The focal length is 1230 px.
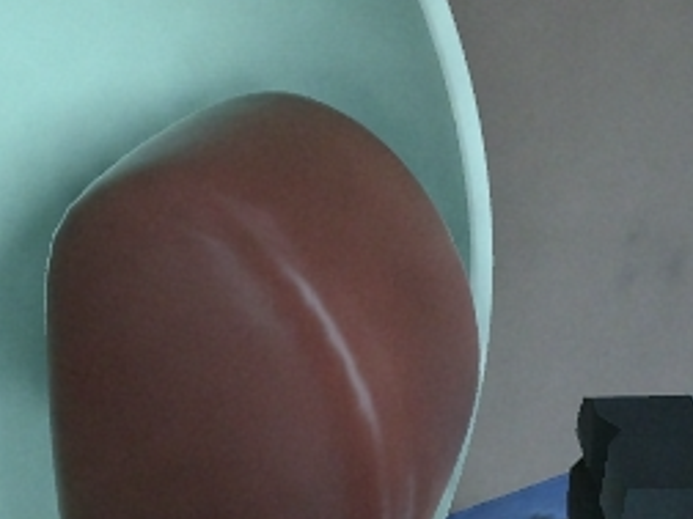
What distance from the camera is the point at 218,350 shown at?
0.112 meters

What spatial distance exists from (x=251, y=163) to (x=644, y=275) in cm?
10.0

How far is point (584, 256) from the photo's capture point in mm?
189

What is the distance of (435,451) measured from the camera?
12.1 centimetres

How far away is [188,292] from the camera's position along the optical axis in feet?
0.363

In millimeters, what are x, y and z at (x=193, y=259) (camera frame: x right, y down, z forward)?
(-14, 0, 110)

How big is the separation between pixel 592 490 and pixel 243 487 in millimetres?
34

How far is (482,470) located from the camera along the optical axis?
0.657ft

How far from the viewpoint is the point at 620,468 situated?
107mm

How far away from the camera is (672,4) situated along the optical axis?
17.6 centimetres

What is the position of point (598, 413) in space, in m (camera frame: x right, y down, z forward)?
(0.023, 0.014, 0.114)

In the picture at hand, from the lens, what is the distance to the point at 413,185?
0.433 ft

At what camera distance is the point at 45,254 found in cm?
14.3

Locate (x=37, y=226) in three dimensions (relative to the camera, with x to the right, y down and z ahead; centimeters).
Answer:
(-3.6, -0.4, 14.1)

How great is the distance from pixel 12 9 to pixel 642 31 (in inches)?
3.52
